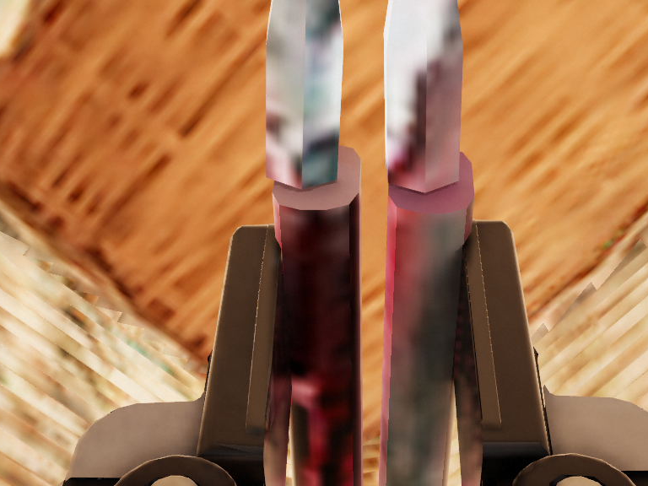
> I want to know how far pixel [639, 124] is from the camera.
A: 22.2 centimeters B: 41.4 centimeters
A
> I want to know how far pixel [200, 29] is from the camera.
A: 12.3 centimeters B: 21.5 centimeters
B
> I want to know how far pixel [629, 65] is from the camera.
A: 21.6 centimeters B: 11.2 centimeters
A
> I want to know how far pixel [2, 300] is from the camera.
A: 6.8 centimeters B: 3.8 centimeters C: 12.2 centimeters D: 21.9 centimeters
D
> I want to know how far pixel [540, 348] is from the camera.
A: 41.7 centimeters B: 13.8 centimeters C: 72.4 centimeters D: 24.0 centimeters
D
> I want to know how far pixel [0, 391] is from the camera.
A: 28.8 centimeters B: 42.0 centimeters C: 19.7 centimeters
C
